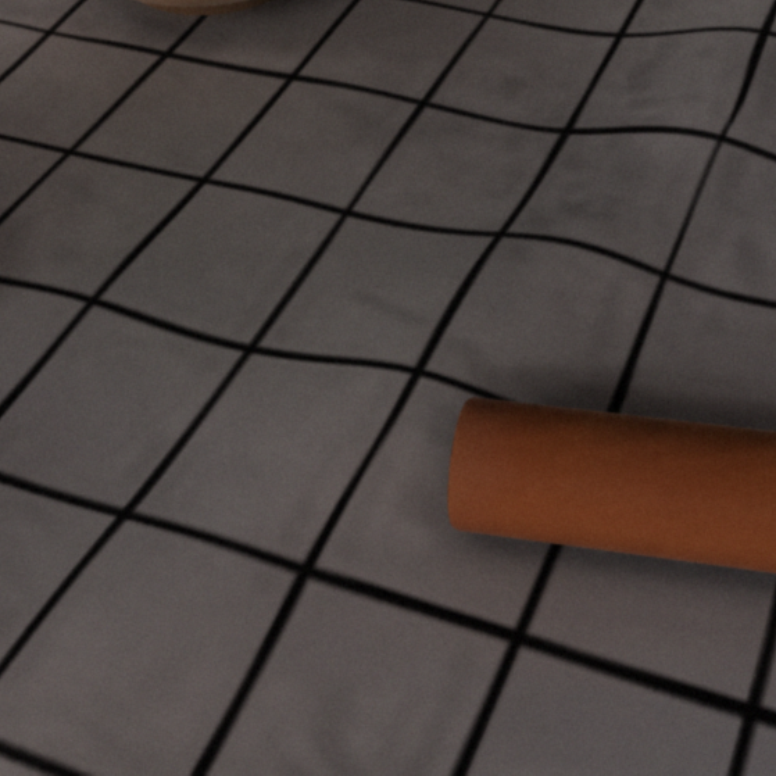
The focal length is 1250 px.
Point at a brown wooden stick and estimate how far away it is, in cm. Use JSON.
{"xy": [587, 493], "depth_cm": 20.3}
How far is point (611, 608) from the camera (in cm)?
21.1
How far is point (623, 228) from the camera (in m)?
0.275
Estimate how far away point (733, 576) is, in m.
0.214
